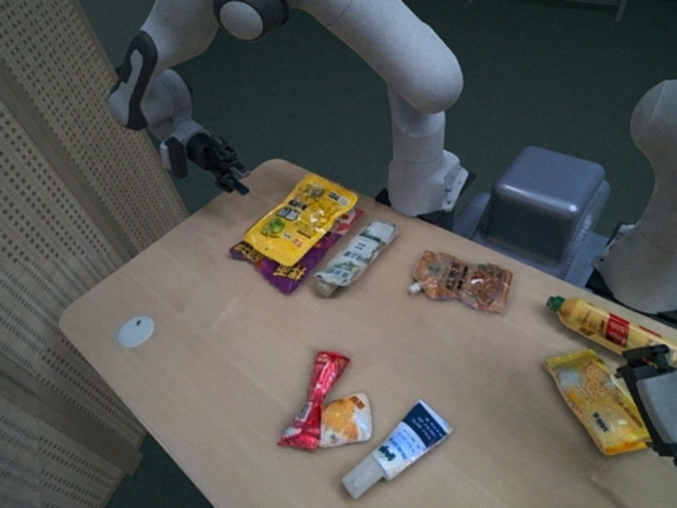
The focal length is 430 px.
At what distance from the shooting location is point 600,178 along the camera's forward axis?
101.3 centimetres

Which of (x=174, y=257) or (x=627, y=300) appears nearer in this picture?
(x=627, y=300)

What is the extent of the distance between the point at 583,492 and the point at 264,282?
2.210 feet

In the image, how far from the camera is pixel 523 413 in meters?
0.696

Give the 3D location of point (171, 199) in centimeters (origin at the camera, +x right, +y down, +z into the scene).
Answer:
(-66.8, -21.7, 172.1)

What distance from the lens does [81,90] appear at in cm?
122.6

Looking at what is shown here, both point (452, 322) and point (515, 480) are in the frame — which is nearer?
point (515, 480)

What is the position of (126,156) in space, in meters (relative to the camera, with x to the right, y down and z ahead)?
(-0.701, -0.322, 1.424)

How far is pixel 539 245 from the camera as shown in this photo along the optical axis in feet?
3.464

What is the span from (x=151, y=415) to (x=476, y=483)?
561mm

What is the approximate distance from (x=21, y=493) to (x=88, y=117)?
101.1cm

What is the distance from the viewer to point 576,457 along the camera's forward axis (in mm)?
644

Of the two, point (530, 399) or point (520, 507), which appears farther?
point (530, 399)

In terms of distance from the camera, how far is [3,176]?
96.4cm

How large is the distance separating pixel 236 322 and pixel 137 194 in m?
0.822

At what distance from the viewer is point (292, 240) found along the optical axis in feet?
3.085

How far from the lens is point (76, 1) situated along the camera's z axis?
1239 mm
